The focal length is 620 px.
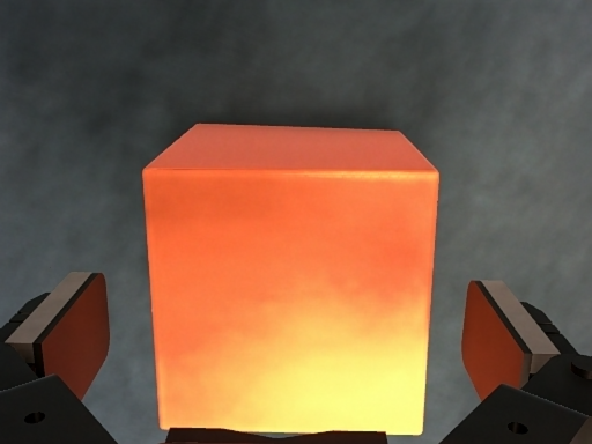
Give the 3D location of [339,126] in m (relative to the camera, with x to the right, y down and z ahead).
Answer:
(0.015, -0.032, 0.210)

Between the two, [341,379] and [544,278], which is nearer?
[341,379]

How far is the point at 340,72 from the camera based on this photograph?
8.06 inches

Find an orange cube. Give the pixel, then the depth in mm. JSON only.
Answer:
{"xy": [290, 237], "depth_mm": 148}

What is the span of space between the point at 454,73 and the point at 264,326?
108mm

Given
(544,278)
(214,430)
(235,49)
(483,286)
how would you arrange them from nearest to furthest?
(214,430) → (483,286) → (235,49) → (544,278)

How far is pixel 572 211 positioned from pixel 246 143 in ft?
0.393

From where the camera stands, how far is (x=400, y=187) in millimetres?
145

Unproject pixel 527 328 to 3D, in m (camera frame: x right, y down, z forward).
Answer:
(0.044, 0.020, 0.120)

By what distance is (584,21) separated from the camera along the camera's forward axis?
200 millimetres

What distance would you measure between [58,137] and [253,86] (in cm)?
6.9

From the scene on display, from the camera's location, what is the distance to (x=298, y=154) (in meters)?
0.161

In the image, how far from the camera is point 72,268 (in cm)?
22.5

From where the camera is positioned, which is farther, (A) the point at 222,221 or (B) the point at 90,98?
(B) the point at 90,98

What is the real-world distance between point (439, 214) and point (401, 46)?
0.059 metres

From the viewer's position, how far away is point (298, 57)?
0.667ft

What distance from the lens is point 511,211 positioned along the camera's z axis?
0.218 meters

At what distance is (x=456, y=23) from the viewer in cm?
20.0
